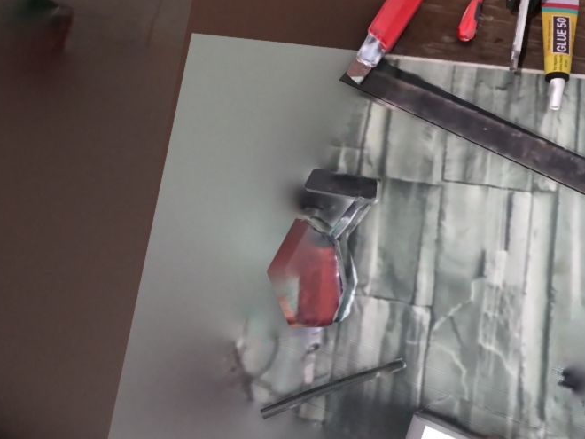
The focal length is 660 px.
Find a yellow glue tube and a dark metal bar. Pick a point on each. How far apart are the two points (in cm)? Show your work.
Yellow glue tube: pixel (557, 13), depth ≈ 58.2 cm
Dark metal bar: pixel (433, 97), depth ≈ 58.1 cm
Difference in the image plane ≈ 13.3 cm
Depth difference = 58.2 - 58.1 = 0.1 cm
Distance = √(difference in the image plane² + depth difference²) = √(13.3² + 0.1²) = 13.3 cm
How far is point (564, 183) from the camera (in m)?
0.548
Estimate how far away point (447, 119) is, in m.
0.575
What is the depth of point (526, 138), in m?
0.562
